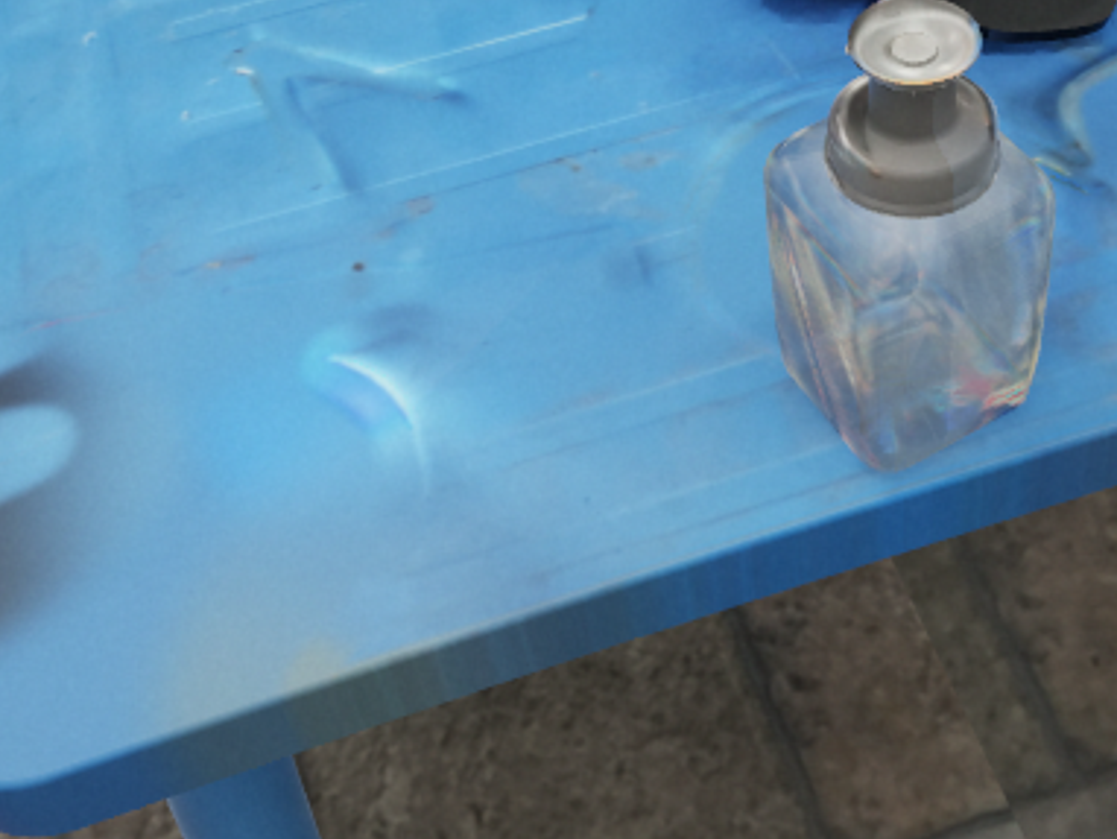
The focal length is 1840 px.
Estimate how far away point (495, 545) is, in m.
0.463
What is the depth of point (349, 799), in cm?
91.9
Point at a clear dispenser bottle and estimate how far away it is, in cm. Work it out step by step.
Position in the image: (969, 320)
Edge pixels: (772, 289), (1043, 308)
Size in the image = sqrt((1043 - 772)^2 + (308 - 289)^2) = 272 px
Physical size: about 6.7 cm
Depth = focal length * physical size / size in the image = 1840 * 6.7 / 272 = 45.3 cm
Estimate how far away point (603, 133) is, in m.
0.564
